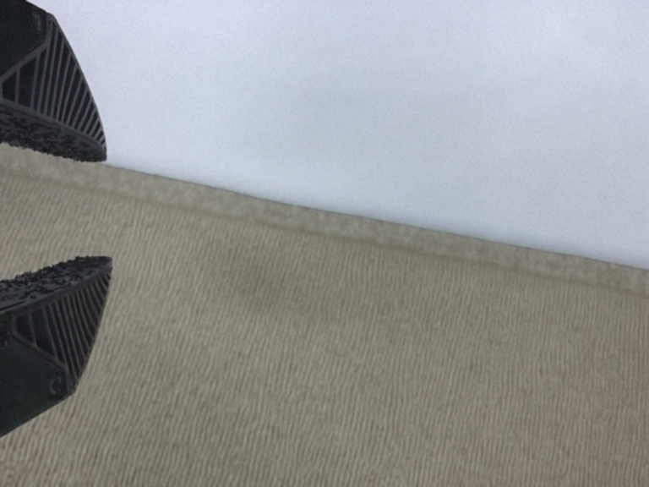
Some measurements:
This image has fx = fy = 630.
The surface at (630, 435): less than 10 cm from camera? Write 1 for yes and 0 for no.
0
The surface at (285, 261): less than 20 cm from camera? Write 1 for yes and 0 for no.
0
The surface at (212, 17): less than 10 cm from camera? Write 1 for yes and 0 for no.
0
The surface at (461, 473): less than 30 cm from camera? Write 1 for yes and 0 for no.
1
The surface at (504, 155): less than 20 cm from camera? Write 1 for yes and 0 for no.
0
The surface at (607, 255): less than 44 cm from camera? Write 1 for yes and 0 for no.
1
